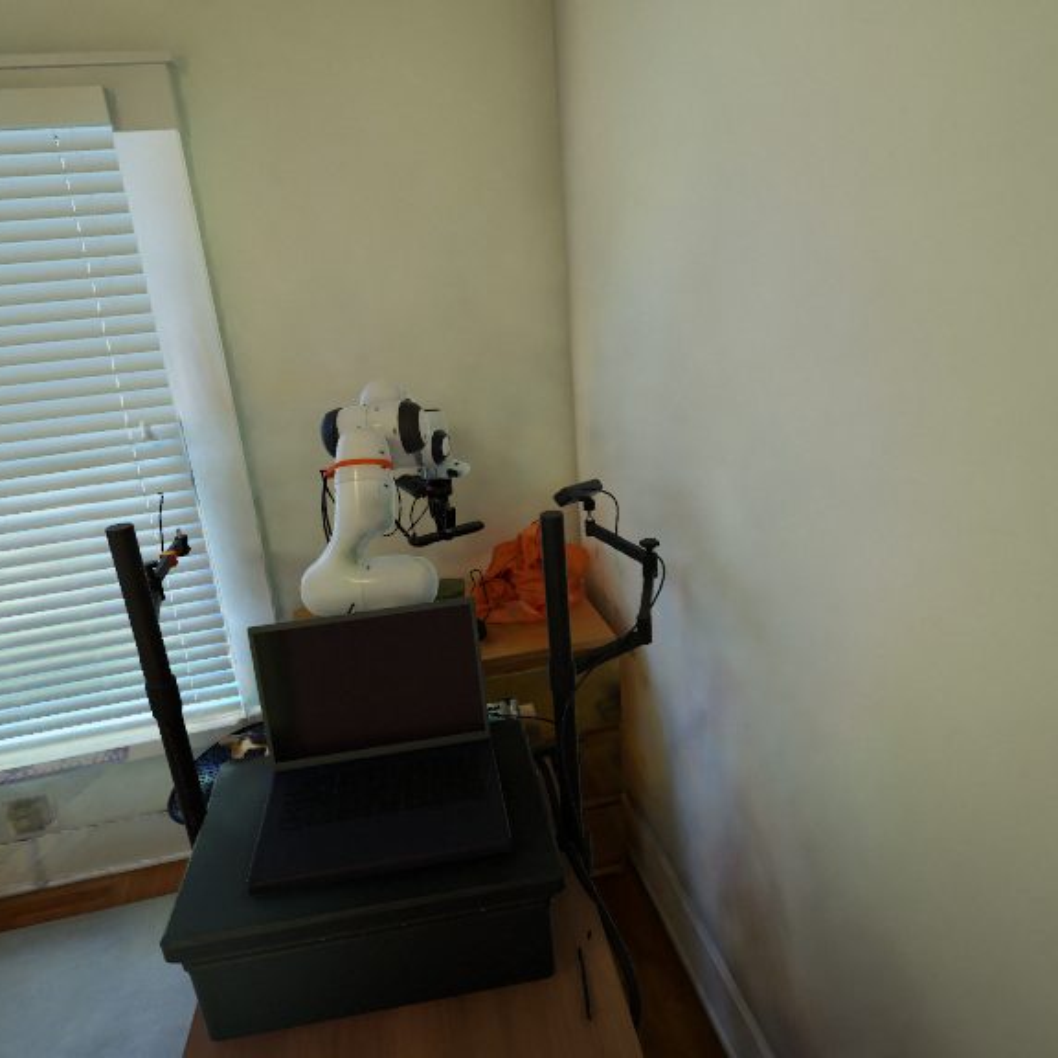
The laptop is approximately 0.35 meters in width.
